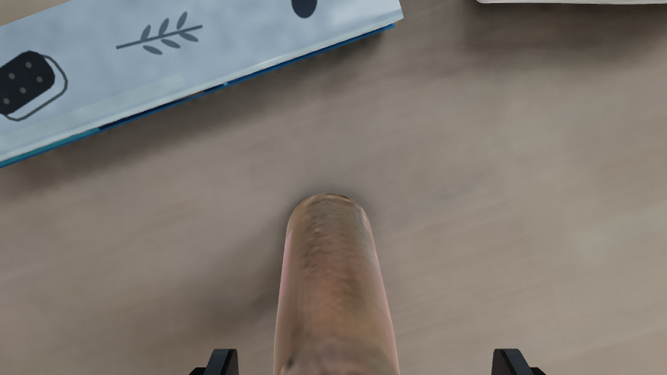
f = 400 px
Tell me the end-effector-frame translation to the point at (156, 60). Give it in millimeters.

75 to the left, 101 up, 29 forward

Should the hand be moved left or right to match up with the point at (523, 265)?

right

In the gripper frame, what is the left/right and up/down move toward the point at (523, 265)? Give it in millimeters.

114 to the right, 37 down

